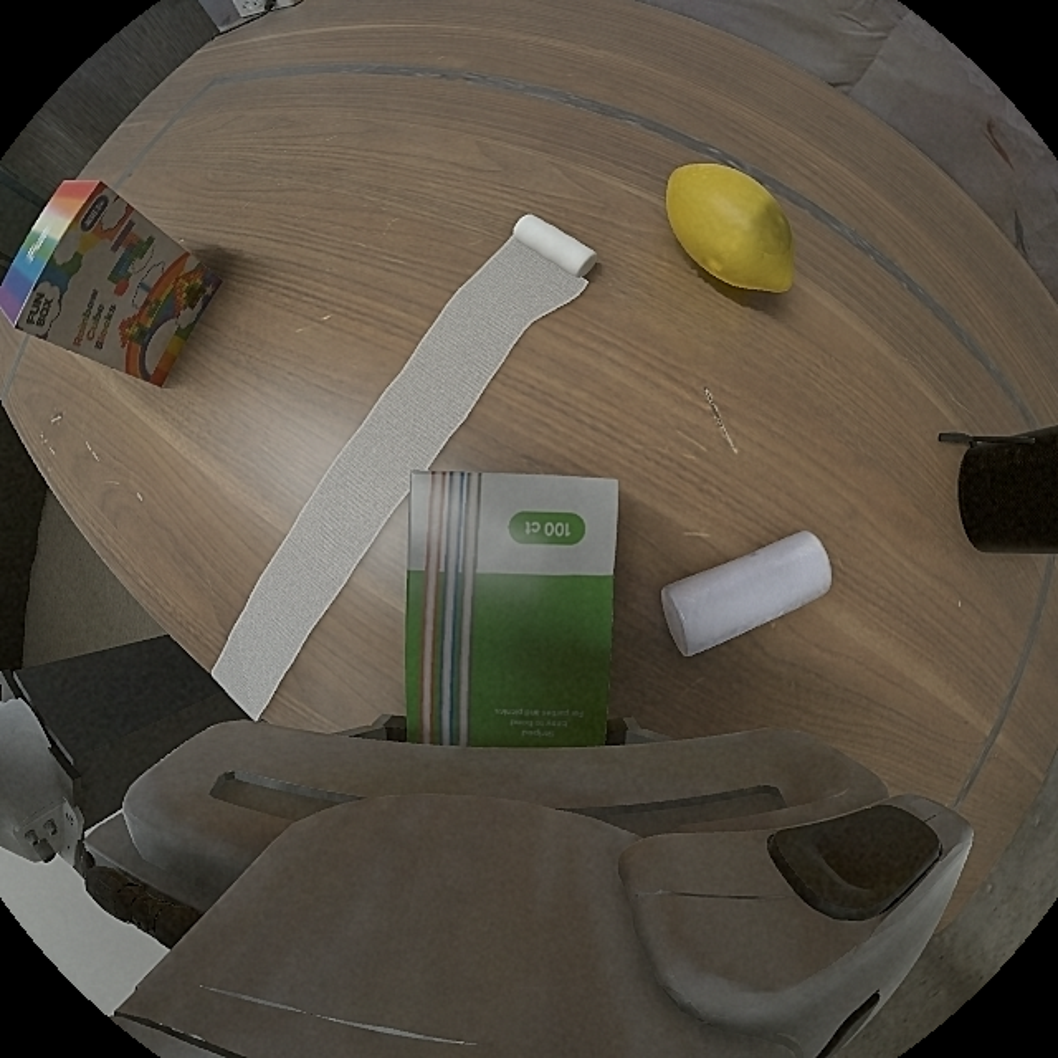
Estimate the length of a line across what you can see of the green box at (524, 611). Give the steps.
Real size ≈ 7.5 cm
Edge pixels: (406, 607), (613, 614)
Size in the image = sqrt((613 - 406)^2 + (614 - 607)^2) = 207 px
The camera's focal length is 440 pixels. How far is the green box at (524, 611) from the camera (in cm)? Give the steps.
Depth = focal length * real size / size in the image = 440 * 7.5 / 207 = 15.9 cm
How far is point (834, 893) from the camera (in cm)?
3.2
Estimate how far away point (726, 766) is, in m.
0.102
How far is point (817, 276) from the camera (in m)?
0.212
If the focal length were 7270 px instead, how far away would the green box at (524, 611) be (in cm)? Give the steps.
Depth = focal length * real size / size in the image = 7270 * 7.5 / 207 = 263.4 cm
